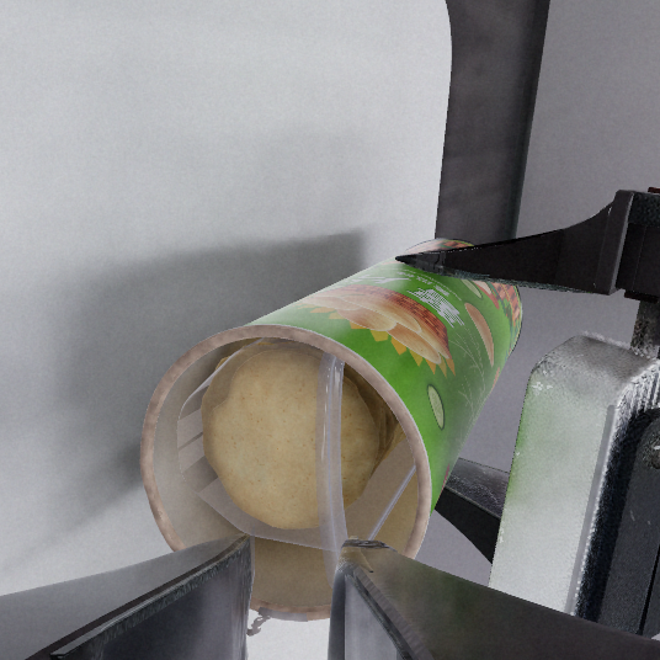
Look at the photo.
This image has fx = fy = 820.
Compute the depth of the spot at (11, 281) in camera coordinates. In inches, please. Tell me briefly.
In camera coordinates, the spot at (11, 281) has a depth of 7.3 inches.
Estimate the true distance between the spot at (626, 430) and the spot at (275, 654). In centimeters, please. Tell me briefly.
The distance separating the spot at (626, 430) and the spot at (275, 654) is roughly 25.9 centimeters.
